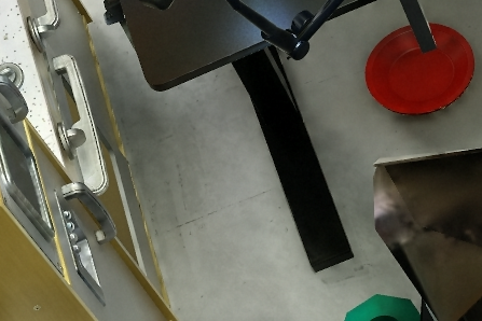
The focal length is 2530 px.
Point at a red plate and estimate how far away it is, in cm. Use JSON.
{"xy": [393, 74], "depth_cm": 407.4}
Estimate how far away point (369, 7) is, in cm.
417.6
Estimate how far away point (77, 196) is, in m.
3.475
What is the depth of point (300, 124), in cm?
407.1
